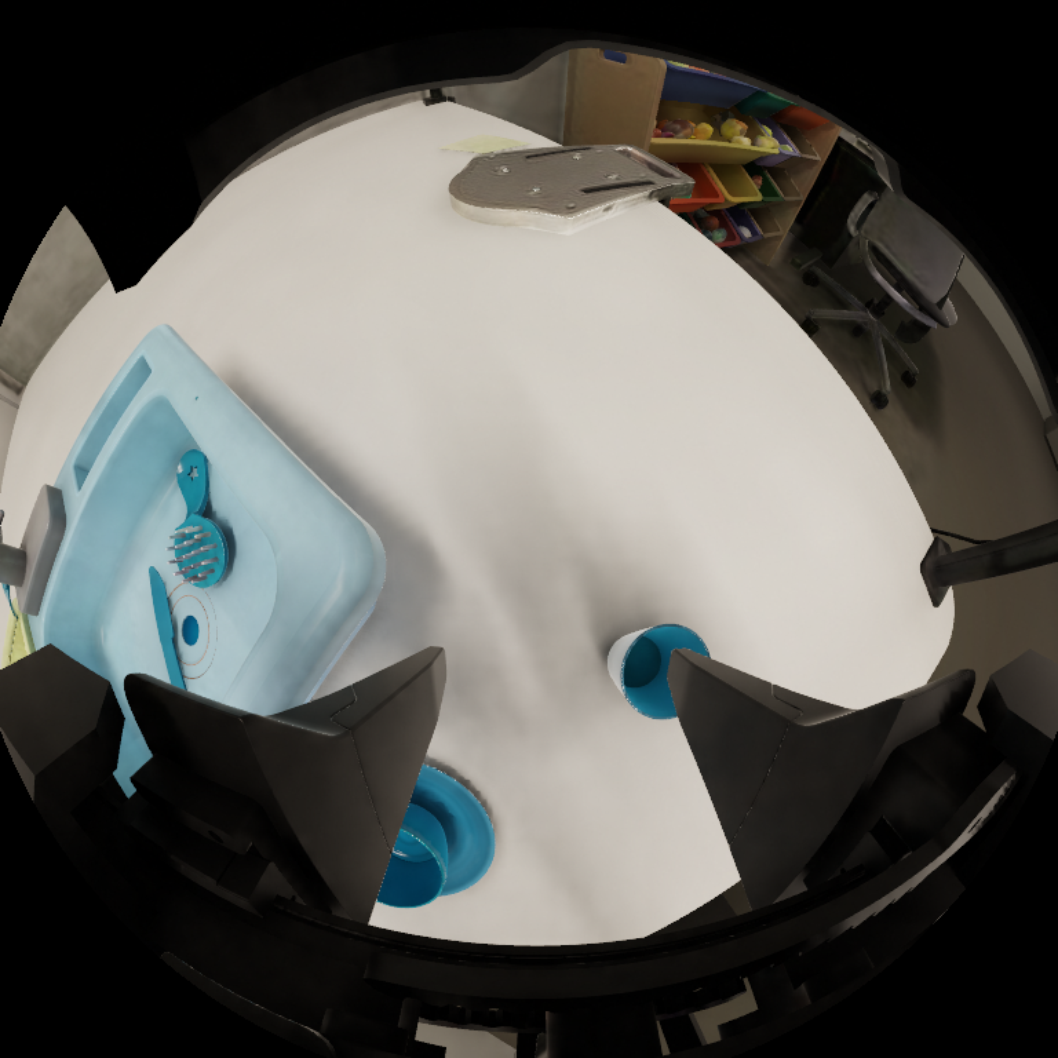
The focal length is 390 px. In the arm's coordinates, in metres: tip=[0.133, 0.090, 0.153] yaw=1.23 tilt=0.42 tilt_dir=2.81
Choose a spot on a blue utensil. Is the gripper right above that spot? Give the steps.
Blue utensil: at (201, 558)
Going straight down, the gripper lands at: (545, 646)
Gap right in the picture: about -0.186 m
Gap up in the picture: about 0.031 m
Picture right, in the arm's axes = (cos(yaw), sin(yaw)) = (cos(1.23), sin(1.23)) = (0.334, 0.942)
Picture up, in the arm's axes = (-sin(yaw), cos(yaw)) = (-0.942, 0.334)
Move = gap right * picture right + gap up * picture up = -0.186 * (0.334, 0.942) + 0.031 * (-0.942, 0.334) = (-0.091, -0.165) m
New position = tip + move = (0.133, 0.090) + (-0.091, -0.165) = (0.042, -0.075) m
Length of the move = sqrt((-0.091)^2 + (-0.165)^2) = 0.188 m
Lined up (within 0.02 m)? 0.188 >= 0.02, so no
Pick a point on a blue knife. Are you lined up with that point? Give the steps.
Blue knife: at (170, 634)
Going straight down, the gripper lands at: (545, 646)
Gap right in the picture: about -0.222 m
Gap up in the picture: about -0.016 m, after correcting for the viewing angle (in raw pixels, the point is above the landing spot)
Picture right, in the arm's axes = (cos(yaw), sin(yaw)) = (cos(1.23), sin(1.23)) = (0.334, 0.942)
Picture up, in the arm's axes = (-sin(yaw), cos(yaw)) = (-0.942, 0.334)
Move = gap right * picture right + gap up * picture up = -0.222 * (0.334, 0.942) + (-0.016) * (-0.942, 0.334) = (-0.059, -0.214) m
New position = tip + move = (0.133, 0.090) + (-0.059, -0.214) = (0.074, -0.124) m
Length of the move = sqrt((-0.059)^2 + (-0.214)^2) = 0.222 m
Lined up (within 0.02 m)? 0.222 >= 0.02, so no
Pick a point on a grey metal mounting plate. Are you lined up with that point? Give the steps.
Grey metal mounting plate: at (533, 186)
Going straight down, the gripper lands at: (545, 646)
Gap right in the picture: about -0.014 m
Gap up in the picture: about 0.405 m
Picture right, in the arm's axes = (cos(yaw), sin(yaw)) = (cos(1.23), sin(1.23)) = (0.334, 0.942)
Picture up, in the arm's axes = (-sin(yaw), cos(yaw)) = (-0.942, 0.334)
Move = gap right * picture right + gap up * picture up = -0.014 * (0.334, 0.942) + 0.405 * (-0.942, 0.334) = (-0.386, 0.122) m
New position = tip + move = (0.133, 0.090) + (-0.386, 0.122) = (-0.253, 0.212) m
Length of the move = sqrt((-0.386)^2 + 0.122^2) = 0.405 m
Lined up (within 0.02 m)? 0.405 >= 0.02, so no
